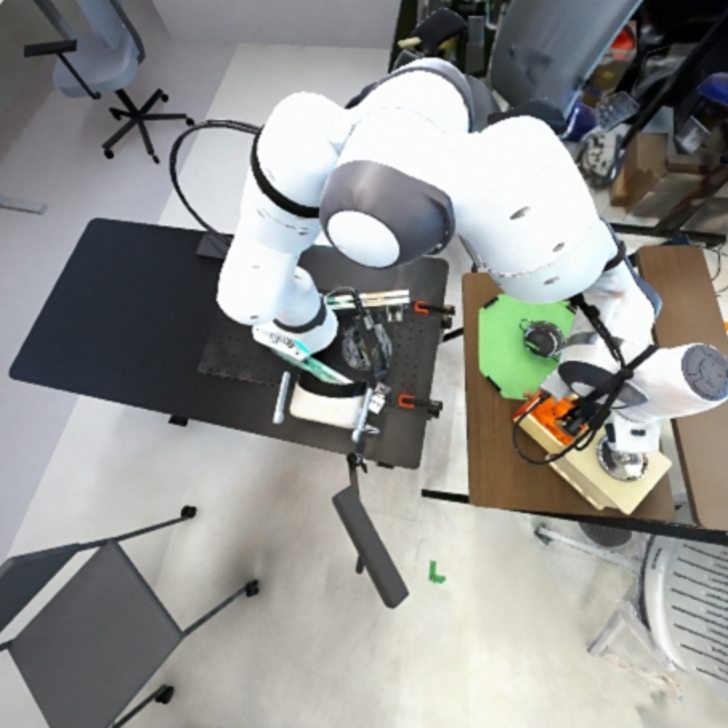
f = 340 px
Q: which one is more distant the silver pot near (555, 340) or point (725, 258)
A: point (725, 258)
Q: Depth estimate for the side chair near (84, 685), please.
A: 1031 millimeters
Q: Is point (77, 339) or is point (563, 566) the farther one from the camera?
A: point (563, 566)
